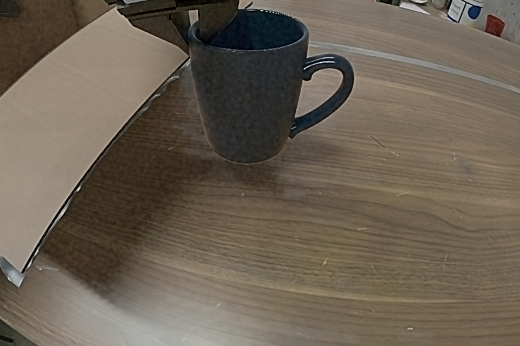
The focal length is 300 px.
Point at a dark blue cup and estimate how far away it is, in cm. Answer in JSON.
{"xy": [234, 86], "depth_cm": 18.0}
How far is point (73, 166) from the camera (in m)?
0.135
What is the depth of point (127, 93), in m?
0.171
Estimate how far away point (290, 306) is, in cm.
20.4
